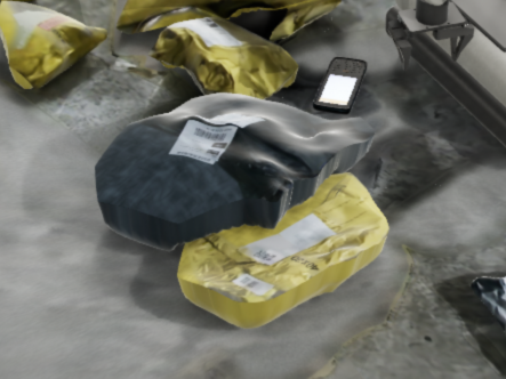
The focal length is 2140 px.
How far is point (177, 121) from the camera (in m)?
3.682
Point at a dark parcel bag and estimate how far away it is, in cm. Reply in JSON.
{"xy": [241, 166], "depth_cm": 355.9}
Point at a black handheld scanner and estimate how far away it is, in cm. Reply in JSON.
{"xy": [329, 93], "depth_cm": 398.5}
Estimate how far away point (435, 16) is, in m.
3.638
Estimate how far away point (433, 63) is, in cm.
396.0
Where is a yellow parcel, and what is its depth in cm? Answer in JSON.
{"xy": [318, 264], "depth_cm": 346.5}
